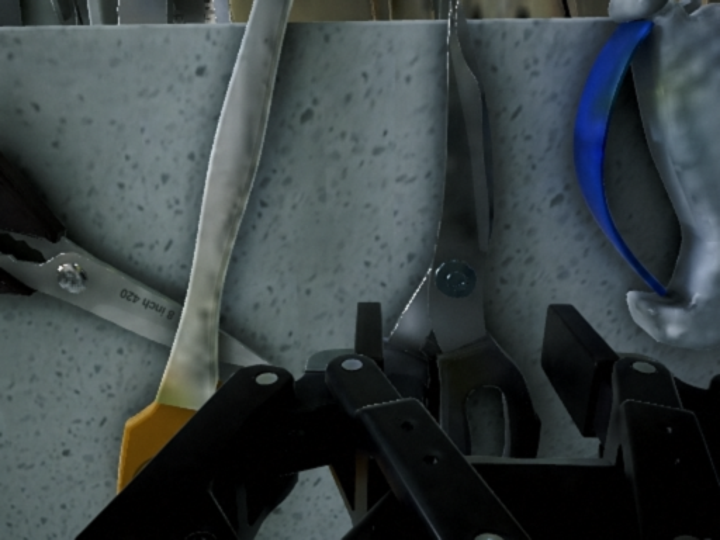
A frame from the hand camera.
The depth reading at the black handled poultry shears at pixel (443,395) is twenty-three centimetres.
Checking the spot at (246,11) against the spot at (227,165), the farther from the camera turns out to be the spot at (246,11).
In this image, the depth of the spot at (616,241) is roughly twenty centimetres.
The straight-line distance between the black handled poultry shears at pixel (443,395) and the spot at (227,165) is thirteen centimetres.
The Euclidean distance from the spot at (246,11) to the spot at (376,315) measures twenty-one centimetres.
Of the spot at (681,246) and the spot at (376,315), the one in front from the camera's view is the spot at (376,315).
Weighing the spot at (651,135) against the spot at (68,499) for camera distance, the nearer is the spot at (651,135).
